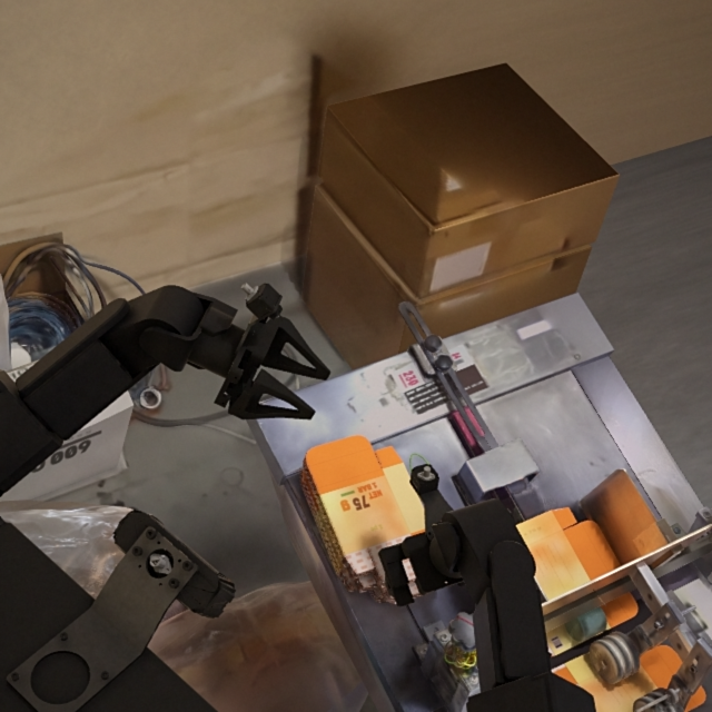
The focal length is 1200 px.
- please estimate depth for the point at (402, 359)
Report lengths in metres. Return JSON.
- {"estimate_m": 1.69}
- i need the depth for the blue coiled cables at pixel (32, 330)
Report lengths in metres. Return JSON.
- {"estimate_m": 2.47}
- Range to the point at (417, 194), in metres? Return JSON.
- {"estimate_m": 2.42}
